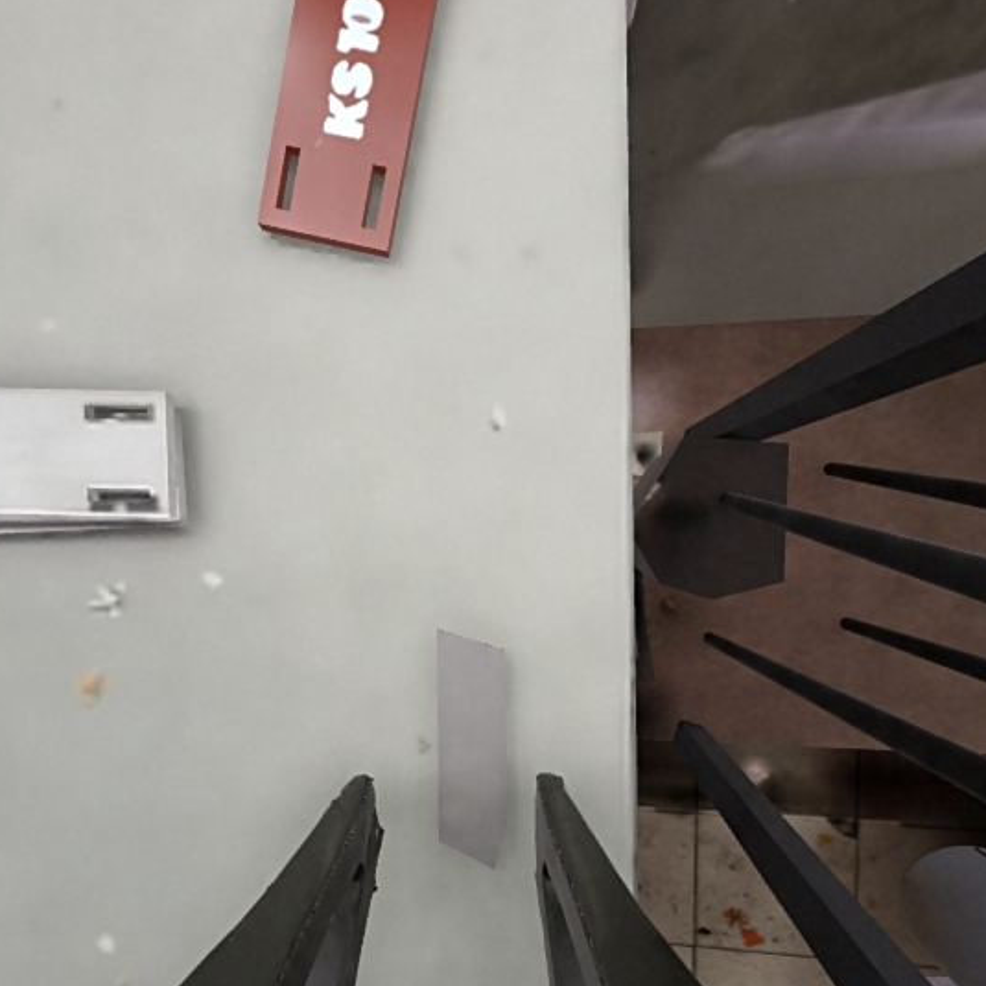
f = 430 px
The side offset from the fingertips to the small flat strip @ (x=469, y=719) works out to 0.1 inches right.
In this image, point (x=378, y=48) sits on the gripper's left.
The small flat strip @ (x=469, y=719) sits 3.9 inches from the camera.
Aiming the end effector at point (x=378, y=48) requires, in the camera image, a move up.
